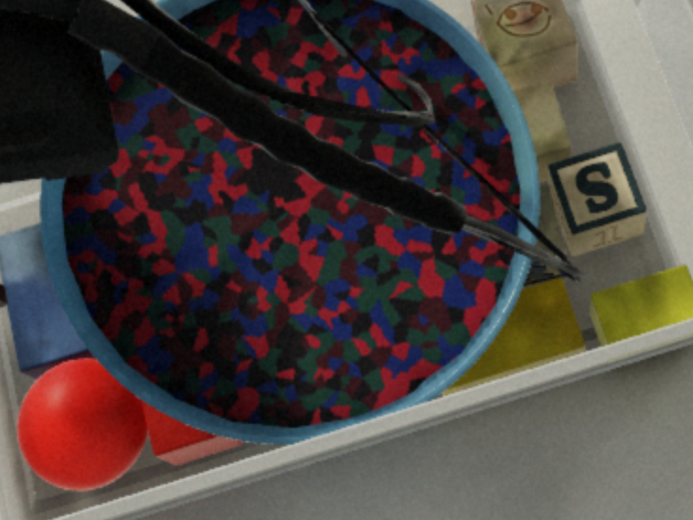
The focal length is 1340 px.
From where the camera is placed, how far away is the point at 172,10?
49.2cm

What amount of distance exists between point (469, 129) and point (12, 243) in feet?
0.622

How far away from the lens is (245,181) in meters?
0.482

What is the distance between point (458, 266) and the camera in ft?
1.550

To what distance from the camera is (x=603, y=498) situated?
1.659ft

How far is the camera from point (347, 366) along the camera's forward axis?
1.526ft

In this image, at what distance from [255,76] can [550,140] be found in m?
0.218

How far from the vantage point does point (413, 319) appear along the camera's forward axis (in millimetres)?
468

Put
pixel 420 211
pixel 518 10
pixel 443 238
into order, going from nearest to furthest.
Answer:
1. pixel 420 211
2. pixel 443 238
3. pixel 518 10

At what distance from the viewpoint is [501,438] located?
1.700 feet

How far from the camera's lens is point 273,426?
46.5 centimetres

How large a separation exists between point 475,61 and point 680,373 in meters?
0.145

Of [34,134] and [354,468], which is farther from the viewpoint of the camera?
[354,468]

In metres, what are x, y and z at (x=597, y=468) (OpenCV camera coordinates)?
(0.096, 0.079, 0.509)

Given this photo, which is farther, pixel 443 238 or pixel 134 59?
pixel 443 238

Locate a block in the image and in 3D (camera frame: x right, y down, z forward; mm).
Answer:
[616, 206], at (102, -20, 502)

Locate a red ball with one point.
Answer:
(63, 417)

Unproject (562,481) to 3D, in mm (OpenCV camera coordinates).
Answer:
(82, 84, 510)

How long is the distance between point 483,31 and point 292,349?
0.150 metres
